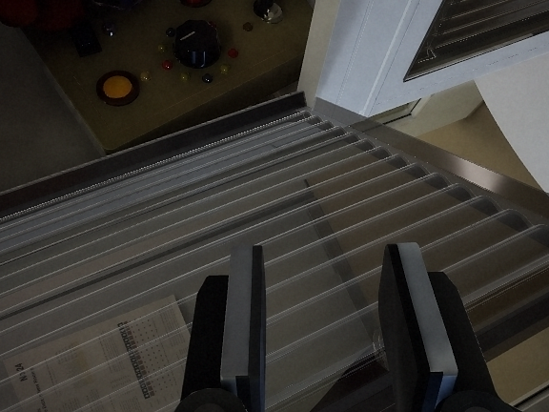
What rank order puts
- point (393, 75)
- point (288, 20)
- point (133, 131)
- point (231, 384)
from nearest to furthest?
point (231, 384) < point (133, 131) < point (393, 75) < point (288, 20)

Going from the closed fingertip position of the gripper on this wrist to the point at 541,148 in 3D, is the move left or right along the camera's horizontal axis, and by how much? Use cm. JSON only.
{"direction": "right", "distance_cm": 27.6}

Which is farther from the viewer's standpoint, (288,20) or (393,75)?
(288,20)

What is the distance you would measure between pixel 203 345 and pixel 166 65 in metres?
0.226

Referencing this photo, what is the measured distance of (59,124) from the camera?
32.1cm

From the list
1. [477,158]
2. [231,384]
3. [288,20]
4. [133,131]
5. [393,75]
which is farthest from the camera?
[477,158]

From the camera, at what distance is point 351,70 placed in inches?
10.68

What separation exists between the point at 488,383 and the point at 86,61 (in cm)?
26.9

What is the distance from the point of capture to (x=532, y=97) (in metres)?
0.550

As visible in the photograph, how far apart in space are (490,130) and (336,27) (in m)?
1.610

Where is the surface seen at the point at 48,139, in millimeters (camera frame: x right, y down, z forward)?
(-132, -39, 316)

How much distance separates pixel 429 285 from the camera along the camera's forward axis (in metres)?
0.102

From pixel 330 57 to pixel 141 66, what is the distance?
0.355 ft

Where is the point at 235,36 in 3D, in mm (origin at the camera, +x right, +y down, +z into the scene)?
(-22, -98, 310)

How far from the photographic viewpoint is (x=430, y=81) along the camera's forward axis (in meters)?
0.327

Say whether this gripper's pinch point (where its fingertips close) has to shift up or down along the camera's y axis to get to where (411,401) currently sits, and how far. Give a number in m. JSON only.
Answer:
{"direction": "down", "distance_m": 0.019}

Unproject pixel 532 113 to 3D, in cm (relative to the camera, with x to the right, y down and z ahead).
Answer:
(27.5, -9.8, 55.8)

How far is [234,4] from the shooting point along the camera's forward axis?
0.320 m

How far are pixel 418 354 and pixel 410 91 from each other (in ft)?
0.861

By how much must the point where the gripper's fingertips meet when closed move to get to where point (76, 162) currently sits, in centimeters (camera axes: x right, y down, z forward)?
(-12.6, -3.9, 19.0)

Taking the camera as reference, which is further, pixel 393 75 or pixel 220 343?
pixel 393 75

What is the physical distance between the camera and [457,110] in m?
1.633

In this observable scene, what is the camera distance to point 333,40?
0.793 ft

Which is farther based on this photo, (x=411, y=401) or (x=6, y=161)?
(x=6, y=161)

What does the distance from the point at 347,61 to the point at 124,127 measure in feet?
0.390

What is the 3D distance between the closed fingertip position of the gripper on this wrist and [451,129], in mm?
1882

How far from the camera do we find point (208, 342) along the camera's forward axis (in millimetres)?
98
